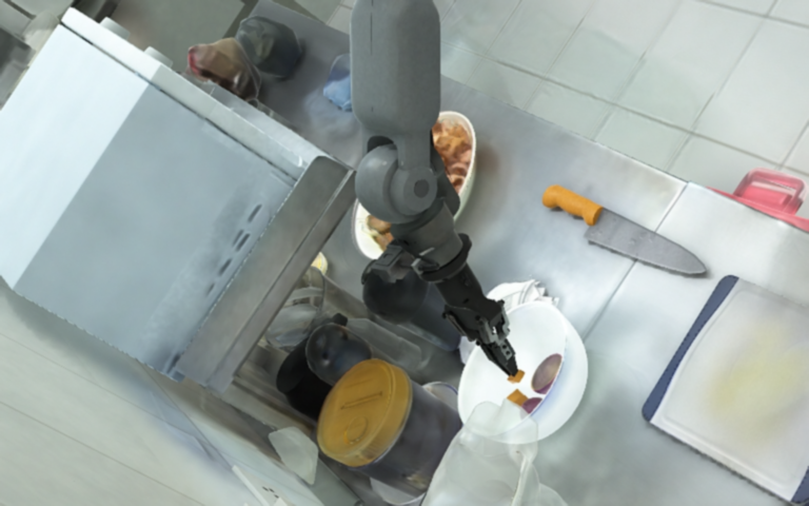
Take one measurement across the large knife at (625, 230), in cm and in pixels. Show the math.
True size ≈ 4.5 cm
Opposite edges: (616, 250), (631, 220)
Size in pixels = √((631 − 616)² + (250 − 220)²) = 34 px
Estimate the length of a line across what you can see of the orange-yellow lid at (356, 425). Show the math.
True size ≈ 13.7 cm
Opposite edges: (339, 461), (388, 363)
Size in pixels = √((388 − 339)² + (461 − 363)²) = 110 px
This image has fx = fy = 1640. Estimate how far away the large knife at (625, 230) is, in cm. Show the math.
Depth = focal length × true size ÷ size in pixels = 1640 × 4.5 ÷ 34 = 217.1 cm
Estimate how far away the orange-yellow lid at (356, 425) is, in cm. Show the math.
Depth = focal length × true size ÷ size in pixels = 1640 × 13.7 ÷ 110 = 204.3 cm
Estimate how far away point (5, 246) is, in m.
2.00
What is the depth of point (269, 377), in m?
2.58
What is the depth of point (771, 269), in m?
1.91
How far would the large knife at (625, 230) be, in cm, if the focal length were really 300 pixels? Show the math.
Depth = focal length × true size ÷ size in pixels = 300 × 4.5 ÷ 34 = 39.7 cm
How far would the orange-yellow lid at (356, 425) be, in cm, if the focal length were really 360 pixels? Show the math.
Depth = focal length × true size ÷ size in pixels = 360 × 13.7 ÷ 110 = 44.8 cm
